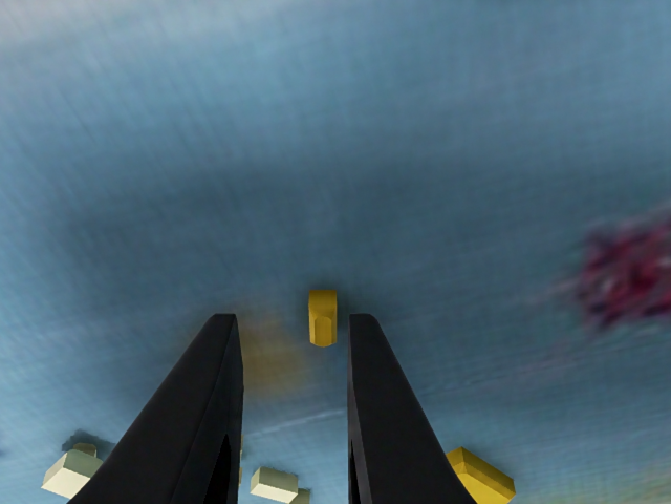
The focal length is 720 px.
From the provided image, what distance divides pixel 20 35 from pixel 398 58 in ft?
0.14

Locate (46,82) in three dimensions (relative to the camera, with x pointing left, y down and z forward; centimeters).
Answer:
(3.3, -1.9, 8.2)

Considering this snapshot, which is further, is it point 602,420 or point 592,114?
point 602,420

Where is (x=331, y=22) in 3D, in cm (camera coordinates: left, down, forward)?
(0.0, -2.5, 7.7)

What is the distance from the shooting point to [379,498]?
0.06m

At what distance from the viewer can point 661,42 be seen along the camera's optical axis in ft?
0.26

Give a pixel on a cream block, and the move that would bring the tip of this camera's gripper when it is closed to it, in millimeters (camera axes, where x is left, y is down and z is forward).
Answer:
(261, 483), offset (8, 31, 36)

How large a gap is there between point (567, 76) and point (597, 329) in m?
0.04

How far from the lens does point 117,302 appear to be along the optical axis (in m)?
0.11

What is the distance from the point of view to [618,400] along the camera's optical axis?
12.3 centimetres

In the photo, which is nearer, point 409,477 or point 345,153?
point 409,477

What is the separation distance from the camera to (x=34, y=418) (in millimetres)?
126

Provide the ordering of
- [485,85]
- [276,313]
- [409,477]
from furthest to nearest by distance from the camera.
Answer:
[276,313] → [485,85] → [409,477]

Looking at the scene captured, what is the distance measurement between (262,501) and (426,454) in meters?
0.09

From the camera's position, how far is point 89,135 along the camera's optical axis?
0.09m

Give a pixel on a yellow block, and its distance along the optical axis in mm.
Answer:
[324,302], 103 mm

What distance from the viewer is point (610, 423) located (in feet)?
0.42

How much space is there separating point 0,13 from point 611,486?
0.436ft

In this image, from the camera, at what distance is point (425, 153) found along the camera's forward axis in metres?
0.09
